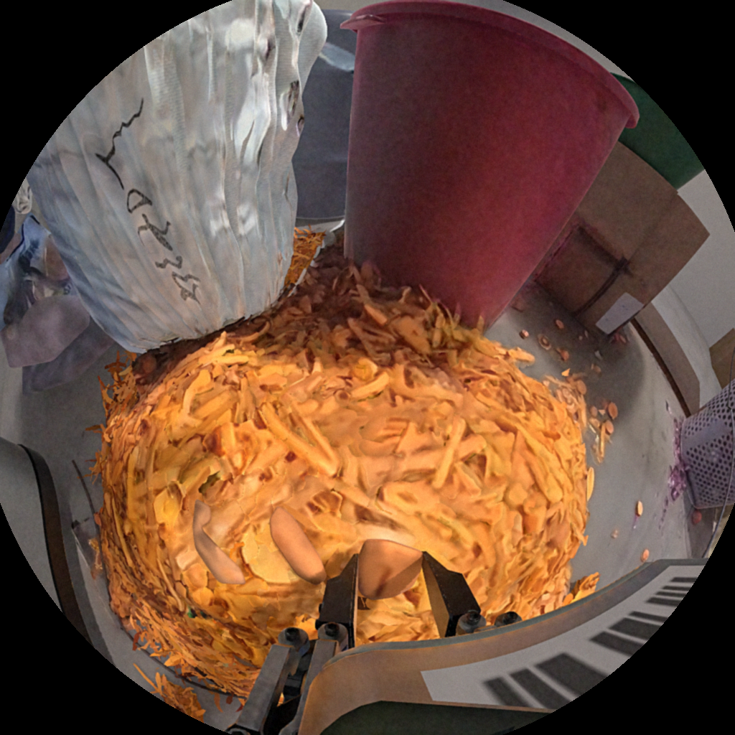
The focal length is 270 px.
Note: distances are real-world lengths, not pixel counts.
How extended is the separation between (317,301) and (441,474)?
0.407 m

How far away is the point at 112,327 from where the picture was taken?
317 millimetres

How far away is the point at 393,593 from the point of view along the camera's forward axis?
0.123 m

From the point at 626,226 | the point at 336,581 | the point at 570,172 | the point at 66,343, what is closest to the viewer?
the point at 336,581

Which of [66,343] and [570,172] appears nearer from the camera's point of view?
[570,172]

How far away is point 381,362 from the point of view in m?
0.339

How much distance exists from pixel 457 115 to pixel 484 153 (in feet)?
0.164

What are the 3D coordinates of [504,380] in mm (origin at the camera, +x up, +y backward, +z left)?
(-21, -404, -224)

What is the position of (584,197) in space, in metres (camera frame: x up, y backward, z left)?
(0.431, -0.428, -0.551)

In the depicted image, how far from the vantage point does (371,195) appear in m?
0.327

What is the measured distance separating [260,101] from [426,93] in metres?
0.166

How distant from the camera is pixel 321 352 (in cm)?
35.7

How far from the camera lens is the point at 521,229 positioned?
27.7 centimetres

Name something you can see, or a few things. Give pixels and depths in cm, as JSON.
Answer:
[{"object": "cardboard box", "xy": [622, 288], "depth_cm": 47.6}, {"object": "dark red bucket", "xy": [520, 140], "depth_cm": 17.3}, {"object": "carrot offcut", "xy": [398, 562], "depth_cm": 11.7}]

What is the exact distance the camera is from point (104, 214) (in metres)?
0.152

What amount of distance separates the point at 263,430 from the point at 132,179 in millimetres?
277

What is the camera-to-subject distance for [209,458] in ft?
0.579

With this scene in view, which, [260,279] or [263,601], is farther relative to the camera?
[260,279]
